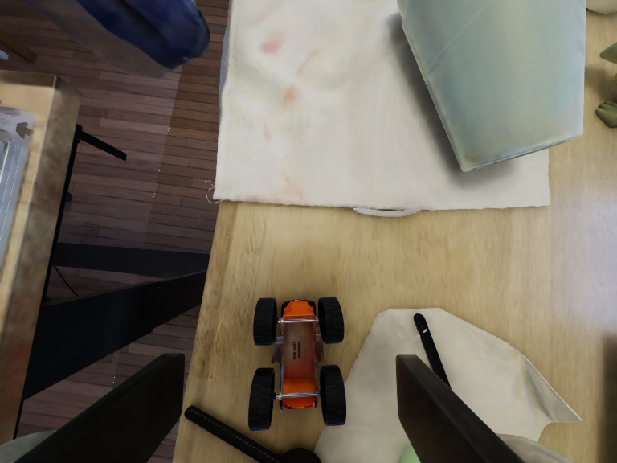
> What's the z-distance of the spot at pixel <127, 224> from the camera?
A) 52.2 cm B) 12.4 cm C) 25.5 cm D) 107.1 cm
D) 107.1 cm
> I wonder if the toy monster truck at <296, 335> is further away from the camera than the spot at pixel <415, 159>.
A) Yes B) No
B) No
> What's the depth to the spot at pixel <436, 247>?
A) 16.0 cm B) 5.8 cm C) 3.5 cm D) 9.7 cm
A) 16.0 cm
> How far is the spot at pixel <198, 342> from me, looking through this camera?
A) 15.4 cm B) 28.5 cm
A) 15.4 cm
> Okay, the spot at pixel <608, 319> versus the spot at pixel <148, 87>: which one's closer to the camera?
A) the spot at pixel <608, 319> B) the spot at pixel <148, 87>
A) the spot at pixel <608, 319>
